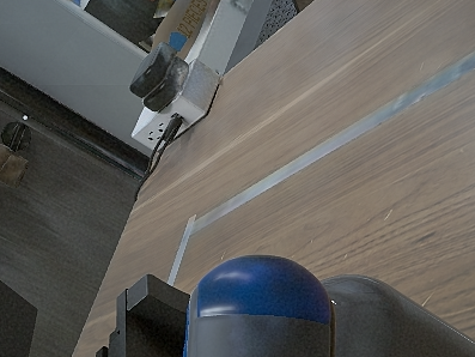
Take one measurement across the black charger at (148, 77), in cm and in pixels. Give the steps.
Real size: about 7.8 cm
Opposite edges: (139, 96), (166, 43)
Apparent size = sqrt((166 - 139)^2 + (96 - 43)^2) = 59 px
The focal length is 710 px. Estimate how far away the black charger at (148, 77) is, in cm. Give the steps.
Distance from the camera = focal length * real size / apparent size = 710 * 7.8 / 59 = 93.9 cm
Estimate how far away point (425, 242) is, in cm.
43.5
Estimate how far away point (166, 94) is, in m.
0.912
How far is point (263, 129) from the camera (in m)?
0.747
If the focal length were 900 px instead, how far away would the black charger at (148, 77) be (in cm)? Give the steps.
Distance from the camera = focal length * real size / apparent size = 900 * 7.8 / 59 = 119.0 cm
